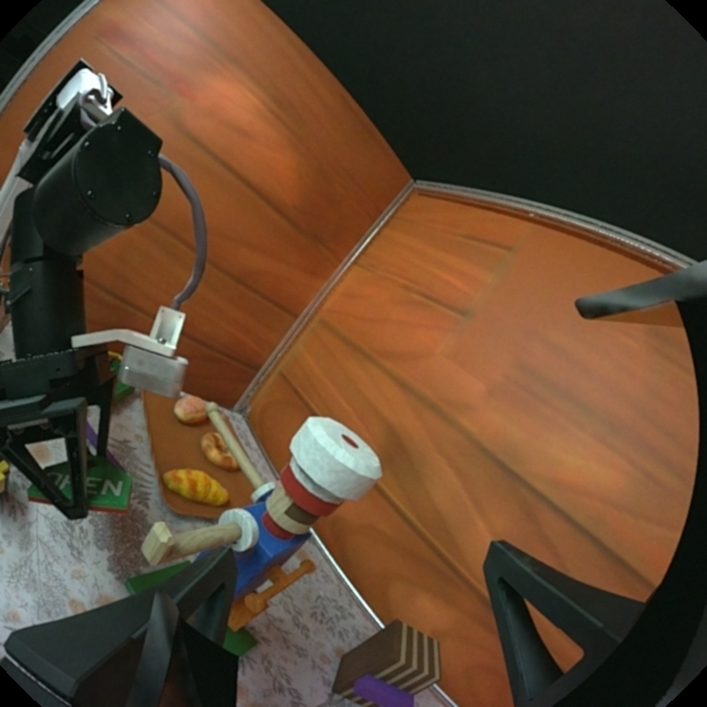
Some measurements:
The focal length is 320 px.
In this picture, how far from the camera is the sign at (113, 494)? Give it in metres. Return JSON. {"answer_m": 0.153}
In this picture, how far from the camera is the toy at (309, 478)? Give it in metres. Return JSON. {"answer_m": 0.225}
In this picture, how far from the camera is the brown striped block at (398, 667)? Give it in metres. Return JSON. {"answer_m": 0.264}
